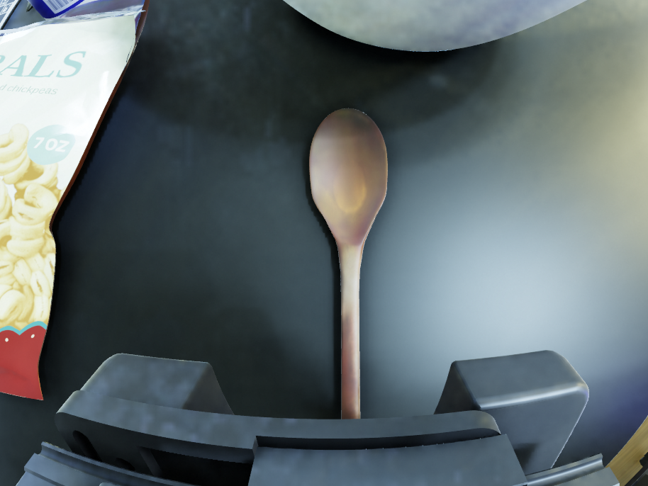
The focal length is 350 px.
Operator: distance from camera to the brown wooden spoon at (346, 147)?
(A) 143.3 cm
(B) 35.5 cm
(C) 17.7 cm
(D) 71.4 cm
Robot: C
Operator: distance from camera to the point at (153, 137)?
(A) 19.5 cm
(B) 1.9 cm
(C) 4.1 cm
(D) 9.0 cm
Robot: A
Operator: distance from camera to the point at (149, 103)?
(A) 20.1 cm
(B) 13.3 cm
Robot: A
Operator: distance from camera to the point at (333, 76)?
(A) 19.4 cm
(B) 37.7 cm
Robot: A
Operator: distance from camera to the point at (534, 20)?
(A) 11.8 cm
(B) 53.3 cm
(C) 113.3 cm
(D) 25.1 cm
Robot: A
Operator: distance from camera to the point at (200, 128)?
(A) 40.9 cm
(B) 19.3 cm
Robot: B
